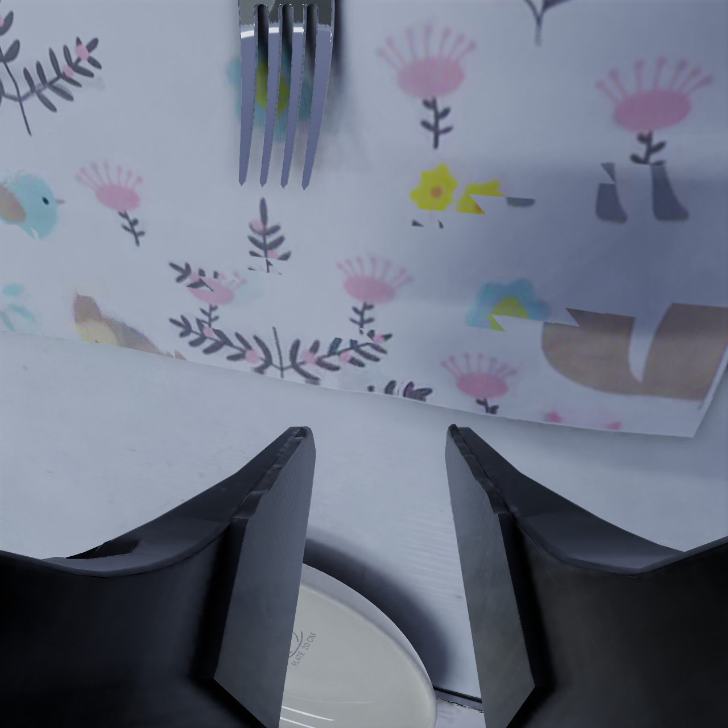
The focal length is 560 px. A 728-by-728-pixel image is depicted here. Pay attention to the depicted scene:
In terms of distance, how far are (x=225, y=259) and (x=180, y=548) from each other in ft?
0.463

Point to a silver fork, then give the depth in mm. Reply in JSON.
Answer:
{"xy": [249, 19], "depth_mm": 147}

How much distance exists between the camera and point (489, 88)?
0.480 ft

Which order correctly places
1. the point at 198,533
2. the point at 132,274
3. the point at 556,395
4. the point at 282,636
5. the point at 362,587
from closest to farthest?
the point at 198,533
the point at 282,636
the point at 556,395
the point at 132,274
the point at 362,587

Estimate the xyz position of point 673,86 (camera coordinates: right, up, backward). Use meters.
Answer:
(0.076, 0.068, -0.136)

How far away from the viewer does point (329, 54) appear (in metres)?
0.145

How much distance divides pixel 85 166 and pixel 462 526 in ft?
0.554

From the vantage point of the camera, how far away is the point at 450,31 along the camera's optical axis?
14.1 cm

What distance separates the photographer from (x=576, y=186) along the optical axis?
0.155 m

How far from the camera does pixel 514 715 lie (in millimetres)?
86

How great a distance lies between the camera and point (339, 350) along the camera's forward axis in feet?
0.674

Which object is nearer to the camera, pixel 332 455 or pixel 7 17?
pixel 7 17

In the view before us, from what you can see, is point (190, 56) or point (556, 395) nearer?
point (190, 56)

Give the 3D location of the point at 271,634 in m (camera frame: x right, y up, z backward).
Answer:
(-0.017, -0.051, -0.104)

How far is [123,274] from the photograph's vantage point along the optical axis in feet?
0.695

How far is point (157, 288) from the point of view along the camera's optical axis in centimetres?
21.2

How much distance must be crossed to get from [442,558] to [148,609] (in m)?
0.223

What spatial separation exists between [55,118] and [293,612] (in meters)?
0.170
